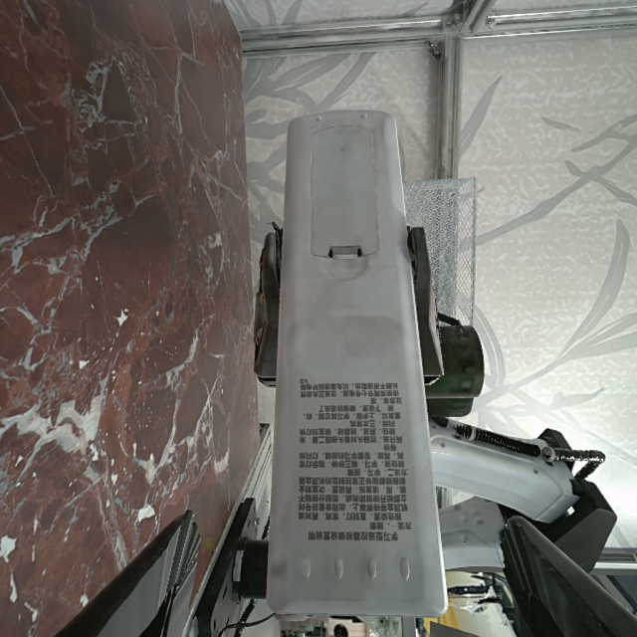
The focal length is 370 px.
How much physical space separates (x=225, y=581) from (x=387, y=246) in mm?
461

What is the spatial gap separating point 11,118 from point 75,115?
5.0 cm

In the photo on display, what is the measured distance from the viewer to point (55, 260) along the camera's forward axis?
205 millimetres

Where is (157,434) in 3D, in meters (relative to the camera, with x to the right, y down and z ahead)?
(-0.137, 0.099, 0.316)

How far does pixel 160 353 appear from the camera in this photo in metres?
0.323

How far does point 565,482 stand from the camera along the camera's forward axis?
1.094 feet

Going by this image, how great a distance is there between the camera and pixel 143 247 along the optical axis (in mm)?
298

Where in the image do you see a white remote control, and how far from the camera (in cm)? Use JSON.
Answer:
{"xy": [329, 346], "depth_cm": 12.2}

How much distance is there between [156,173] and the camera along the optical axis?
0.321 meters

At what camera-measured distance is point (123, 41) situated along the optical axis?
0.898 feet

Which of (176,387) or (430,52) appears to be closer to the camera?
(176,387)

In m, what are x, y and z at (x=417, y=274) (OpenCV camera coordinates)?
(0.036, -0.016, 0.133)

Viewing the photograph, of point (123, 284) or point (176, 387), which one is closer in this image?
point (123, 284)

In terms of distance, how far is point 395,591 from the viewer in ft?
0.314

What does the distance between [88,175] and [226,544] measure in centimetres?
46.1

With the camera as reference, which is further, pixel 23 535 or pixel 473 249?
pixel 473 249

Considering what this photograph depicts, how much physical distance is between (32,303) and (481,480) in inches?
14.28

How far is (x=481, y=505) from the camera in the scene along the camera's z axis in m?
0.414

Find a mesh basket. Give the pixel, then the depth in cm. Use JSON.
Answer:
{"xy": [475, 225], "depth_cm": 57.6}
